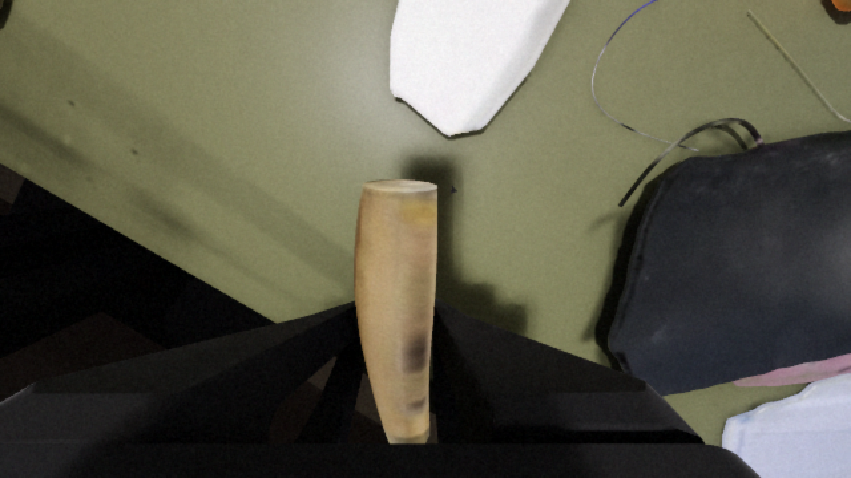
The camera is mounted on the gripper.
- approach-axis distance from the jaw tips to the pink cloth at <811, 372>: 6.1 cm
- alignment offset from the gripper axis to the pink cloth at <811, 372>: right by 25.9 cm and down by 7.9 cm
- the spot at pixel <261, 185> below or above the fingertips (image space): above
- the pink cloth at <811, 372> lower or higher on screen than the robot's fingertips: lower
